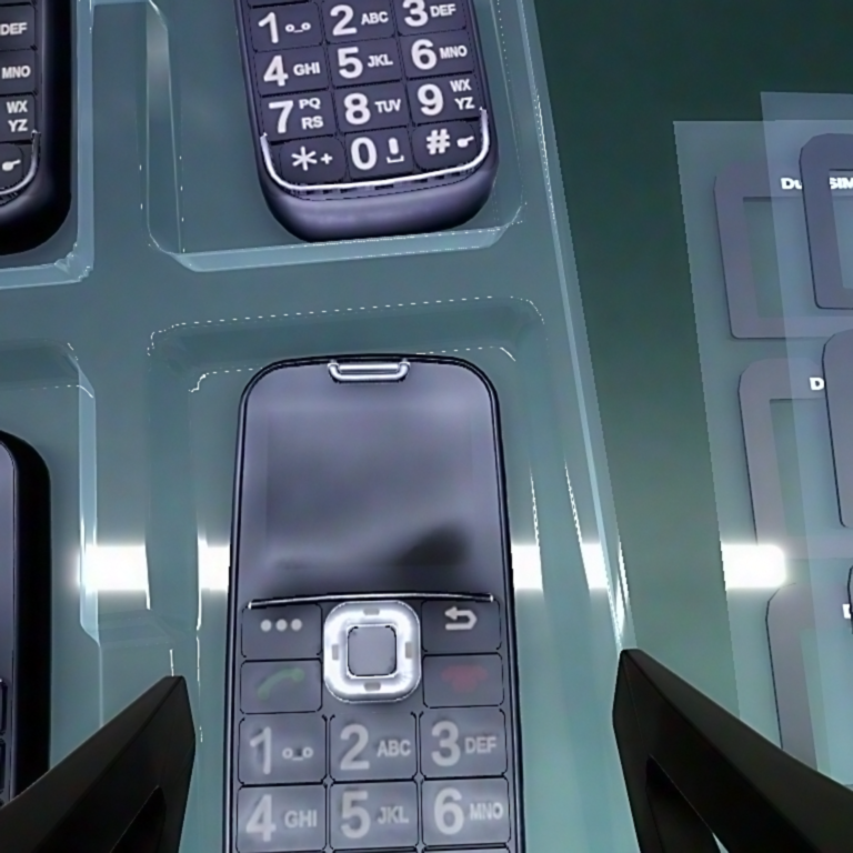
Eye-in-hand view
Before approaching the phone at (425, 723), the arm must first move 4 millimetres to the right and 21 millimetres down.
The forward distance from the fingertips along the tool axis to the phone at (425, 723) is 15 millimetres.
Seen from the wrist camera, point (295, 131) is offset from the fingertips by 21 millimetres to the left.
Seen from the gripper's frame, the fingertips reach point (14, 704) by moving 69 millimetres to the left, 17 millimetres down and 19 millimetres forward.
Point (355, 541) has a depth from the camera of 142 millimetres.
Taken left-right from the claw, point (355, 541) is located 8 millimetres to the left.
